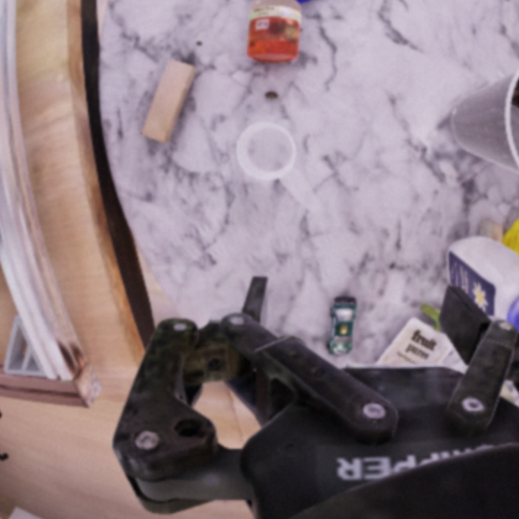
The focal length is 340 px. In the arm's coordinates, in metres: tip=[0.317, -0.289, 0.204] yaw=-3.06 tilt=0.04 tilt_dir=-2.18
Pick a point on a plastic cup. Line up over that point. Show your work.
Plastic cup: at (475, 116)
Spot straight below the gripper: (323, 217)
Error right in the image ≈ 0.111 m
Error up in the image ≈ 0.108 m
Image right, in the arm's axes = (cos(yaw), sin(yaw)) = (cos(-3.06), sin(-3.06)) = (-0.997, -0.082)
Image up, in the arm's axes = (-sin(yaw), cos(yaw)) = (0.082, -0.997)
Move = error right * image right + error up * image up = 0.111 * (-0.997, -0.082) + 0.108 * (0.082, -0.997) = (-0.102, -0.117) m
Target = tip + move = (0.317, -0.289) + (-0.102, -0.117) = (0.215, -0.406) m
Distance to move = sqrt((-0.102)^2 + (-0.117)^2) = 0.155 m
Lined up already (within 0.02 m)? 0.155 >= 0.02, so no
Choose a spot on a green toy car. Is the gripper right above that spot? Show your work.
Green toy car: at (347, 306)
Spot straight below the gripper: (323, 217)
Error right in the image ≈ 0.030 m
Error up in the image ≈ -0.087 m
Image right, in the arm's axes = (cos(yaw), sin(yaw)) = (cos(-3.06), sin(-3.06)) = (-0.997, -0.082)
Image up, in the arm's axes = (-sin(yaw), cos(yaw)) = (0.082, -0.997)
Move = error right * image right + error up * image up = 0.030 * (-0.997, -0.082) + (-0.087) * (0.082, -0.997) = (-0.037, 0.084) m
Target = tip + move = (0.317, -0.289) + (-0.037, 0.084) = (0.280, -0.205) m
Distance to move = sqrt((-0.037)^2 + 0.084^2) = 0.092 m
Lined up (within 0.02 m)? 0.092 >= 0.02, so no
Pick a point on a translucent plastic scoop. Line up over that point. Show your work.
Translucent plastic scoop: at (277, 154)
Spot straight below the gripper: (323, 217)
Error right in the image ≈ -0.047 m
Error up in the image ≈ 0.058 m
Image right, in the arm's axes = (cos(yaw), sin(yaw)) = (cos(-3.06), sin(-3.06)) = (-0.997, -0.082)
Image up, in the arm's axes = (-sin(yaw), cos(yaw)) = (0.082, -0.997)
Move = error right * image right + error up * image up = -0.047 * (-0.997, -0.082) + 0.058 * (0.082, -0.997) = (0.052, -0.054) m
Target = tip + move = (0.317, -0.289) + (0.052, -0.054) = (0.369, -0.343) m
Distance to move = sqrt(0.052^2 + (-0.054)^2) = 0.075 m
Lined up already (within 0.02 m)? 0.075 >= 0.02, so no
